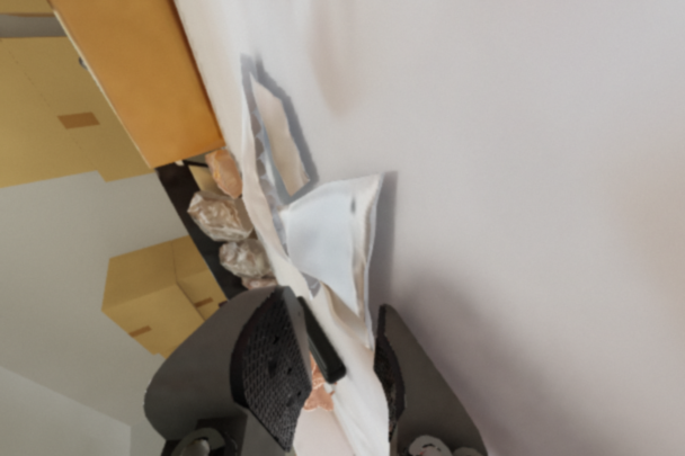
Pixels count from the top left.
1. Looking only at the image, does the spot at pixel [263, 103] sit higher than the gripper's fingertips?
Yes.
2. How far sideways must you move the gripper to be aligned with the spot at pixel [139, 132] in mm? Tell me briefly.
Maybe 285 millimeters left.
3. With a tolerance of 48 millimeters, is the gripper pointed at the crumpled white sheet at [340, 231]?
yes
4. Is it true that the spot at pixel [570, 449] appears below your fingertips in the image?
Yes.
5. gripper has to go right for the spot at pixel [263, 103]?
no
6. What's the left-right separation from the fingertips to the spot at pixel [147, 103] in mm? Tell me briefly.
Looks like 263 millimeters left.
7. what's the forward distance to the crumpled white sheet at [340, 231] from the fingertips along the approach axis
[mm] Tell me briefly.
Around 14 millimeters to go.
